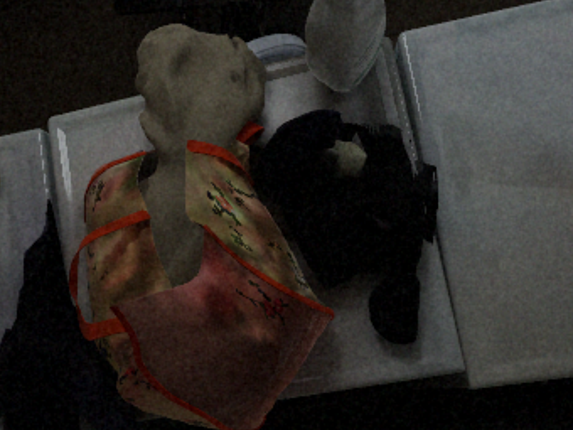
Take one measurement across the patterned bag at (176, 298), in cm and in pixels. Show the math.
True size ≈ 33.7 cm
Edge pixels: (82, 334), (293, 254)
Apparent size = √((293 - 82)² + (334 - 254)²) = 226 px
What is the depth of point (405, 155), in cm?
116.0
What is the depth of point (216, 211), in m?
0.941
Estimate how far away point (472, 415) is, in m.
2.158
